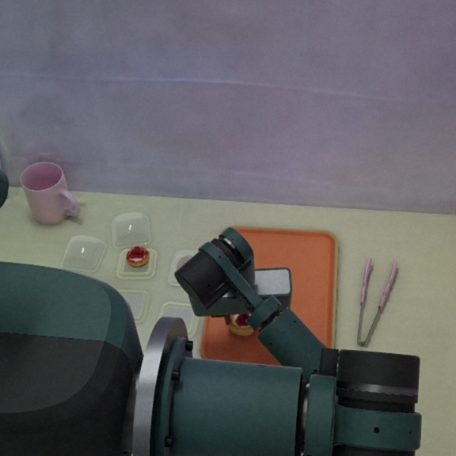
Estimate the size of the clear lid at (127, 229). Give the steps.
Real size ≈ 7.1 cm
Edge pixels: (111, 232), (149, 227)
Size in the image = √((149 - 111)² + (232 - 227)²) = 38 px
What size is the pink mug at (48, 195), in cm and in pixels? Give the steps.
Real size ≈ 12.0 cm
Edge pixels: (34, 163), (60, 222)
Size in the image = √((60 - 34)² + (222 - 163)²) = 64 px
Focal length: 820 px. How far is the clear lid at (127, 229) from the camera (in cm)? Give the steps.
Distance = focal length × real size / size in the image = 820 × 7.1 / 38 = 153.2 cm
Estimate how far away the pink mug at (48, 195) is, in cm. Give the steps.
Distance = focal length × real size / size in the image = 820 × 12.0 / 64 = 153.8 cm
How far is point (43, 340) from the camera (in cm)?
70.8
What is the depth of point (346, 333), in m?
1.369
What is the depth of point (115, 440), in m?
0.728
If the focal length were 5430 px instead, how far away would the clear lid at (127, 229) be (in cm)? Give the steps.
Distance = focal length × real size / size in the image = 5430 × 7.1 / 38 = 1014.6 cm
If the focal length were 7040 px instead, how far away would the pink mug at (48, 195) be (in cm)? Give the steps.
Distance = focal length × real size / size in the image = 7040 × 12.0 / 64 = 1320.0 cm
